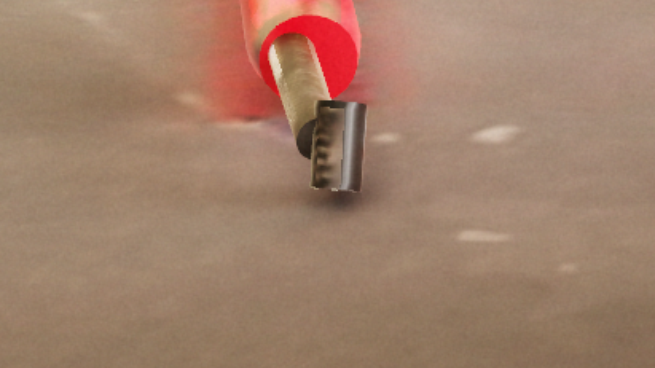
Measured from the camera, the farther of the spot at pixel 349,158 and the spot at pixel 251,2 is the spot at pixel 251,2.
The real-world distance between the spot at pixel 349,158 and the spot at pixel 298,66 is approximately 38 millimetres.
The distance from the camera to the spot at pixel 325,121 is 369 millimetres.
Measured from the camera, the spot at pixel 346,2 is 436 millimetres away.
